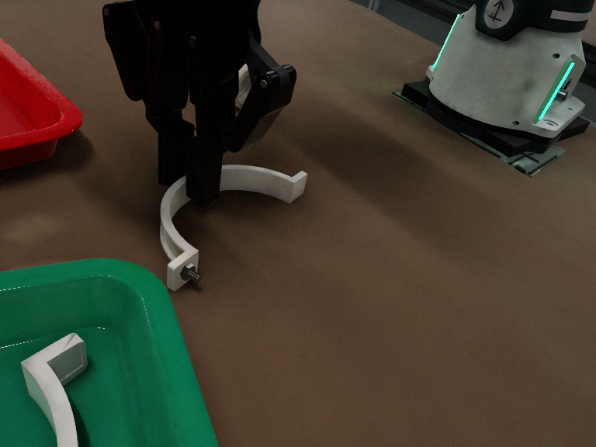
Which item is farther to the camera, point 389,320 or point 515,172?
point 515,172

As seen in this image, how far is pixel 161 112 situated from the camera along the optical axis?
308 mm

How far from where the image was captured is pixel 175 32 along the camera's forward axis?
27.2 centimetres

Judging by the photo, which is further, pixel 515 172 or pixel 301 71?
pixel 301 71

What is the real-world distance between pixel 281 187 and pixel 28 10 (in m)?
0.46

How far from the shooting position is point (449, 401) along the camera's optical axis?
260mm

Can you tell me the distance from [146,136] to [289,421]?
28.3 cm

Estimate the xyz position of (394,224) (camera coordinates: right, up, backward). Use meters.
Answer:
(0.079, -0.001, -0.381)

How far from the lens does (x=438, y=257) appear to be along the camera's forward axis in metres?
0.36

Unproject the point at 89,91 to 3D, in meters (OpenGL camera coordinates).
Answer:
(-0.203, 0.128, -0.455)

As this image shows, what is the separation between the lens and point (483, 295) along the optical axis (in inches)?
13.17

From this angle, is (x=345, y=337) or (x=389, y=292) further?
(x=389, y=292)

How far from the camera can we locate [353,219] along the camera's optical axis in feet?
1.23

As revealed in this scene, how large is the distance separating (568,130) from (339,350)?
0.49 metres

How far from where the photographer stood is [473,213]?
16.50 inches

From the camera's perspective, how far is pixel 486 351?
0.29 m

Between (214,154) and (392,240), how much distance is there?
15.3cm
